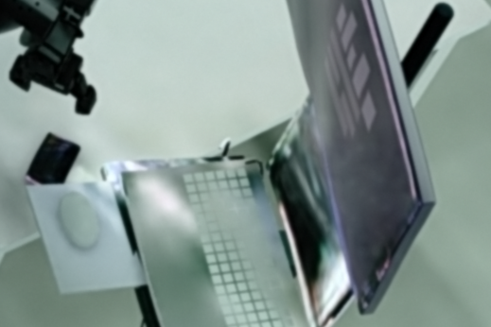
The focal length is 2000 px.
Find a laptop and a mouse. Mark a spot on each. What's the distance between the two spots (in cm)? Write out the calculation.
Laptop: pixel (247, 271), depth ≈ 306.8 cm
Mouse: pixel (83, 212), depth ≈ 302.3 cm
Offset in the image plane ≈ 26.4 cm
Depth offset = 306.8 - 302.3 = 4.5 cm
Total distance = sqrt(offset in the image plane^2 + depth offset^2) = sqrt(26.4^2 + 4.5^2) = 26.8 cm
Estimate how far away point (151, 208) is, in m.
3.078
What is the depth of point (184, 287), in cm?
302.1
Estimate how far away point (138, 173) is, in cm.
310.4
